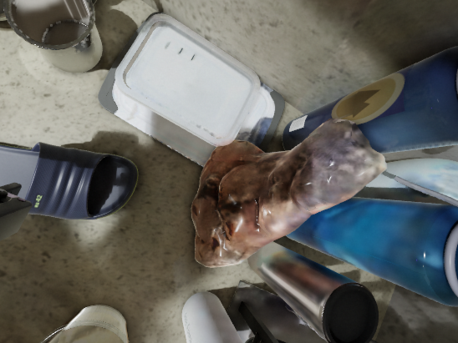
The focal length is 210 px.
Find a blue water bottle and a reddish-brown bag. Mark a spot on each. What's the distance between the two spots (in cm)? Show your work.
Blue water bottle: pixel (440, 233), depth: about 18.9 cm
Reddish-brown bag: pixel (274, 193), depth: about 30.2 cm
Offset across the image: about 11.0 cm
Depth offset = 30.2 - 18.9 = 11.3 cm
Distance = sqrt(offset across the image^2 + depth offset^2) = sqrt(11.0^2 + 11.3^2) = 15.8 cm
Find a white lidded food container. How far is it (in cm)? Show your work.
Position in the image: (180, 77)
Opposite edges: (132, 45), (245, 117)
Span in pixels = sqrt((245 - 132)^2 + (117 - 45)^2) = 134 px
True span: about 22.8 cm
Distance = focal length * true span / span in pixels = 210 * 22.8 / 134 = 35.7 cm
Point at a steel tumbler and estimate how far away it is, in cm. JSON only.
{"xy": [278, 269], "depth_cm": 30.5}
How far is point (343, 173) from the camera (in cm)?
26.5
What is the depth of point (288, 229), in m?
0.308
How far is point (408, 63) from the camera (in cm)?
25.8
